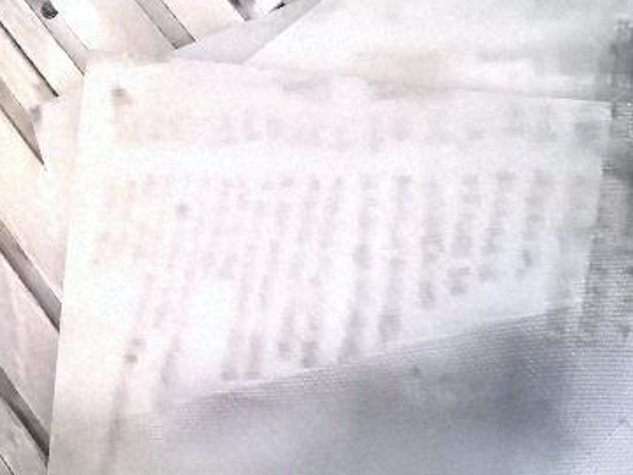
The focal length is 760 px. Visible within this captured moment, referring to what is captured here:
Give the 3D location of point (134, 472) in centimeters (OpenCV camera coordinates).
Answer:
(-7.4, 9.6, 30.4)

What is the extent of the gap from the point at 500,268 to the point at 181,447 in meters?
0.146

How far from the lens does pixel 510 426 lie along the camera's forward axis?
311mm

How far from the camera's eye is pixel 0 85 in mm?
346

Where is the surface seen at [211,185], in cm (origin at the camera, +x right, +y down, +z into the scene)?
(-4.3, -2.1, 30.4)

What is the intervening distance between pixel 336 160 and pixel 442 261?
0.189ft

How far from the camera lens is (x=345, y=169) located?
0.310m

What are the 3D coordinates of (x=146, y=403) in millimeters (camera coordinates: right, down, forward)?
(-69, 68, 304)

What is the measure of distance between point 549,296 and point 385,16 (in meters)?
0.130

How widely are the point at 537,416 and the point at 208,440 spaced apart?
5.06 inches

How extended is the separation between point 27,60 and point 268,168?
12.9 centimetres

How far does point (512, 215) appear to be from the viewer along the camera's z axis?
0.314 m

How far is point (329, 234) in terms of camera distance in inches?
12.17

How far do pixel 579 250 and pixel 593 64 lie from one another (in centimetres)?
7.5

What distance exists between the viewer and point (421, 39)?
12.65 inches

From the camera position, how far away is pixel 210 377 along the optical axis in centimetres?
30.5

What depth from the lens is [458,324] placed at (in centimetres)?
31.2

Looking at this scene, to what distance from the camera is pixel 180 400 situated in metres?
0.305
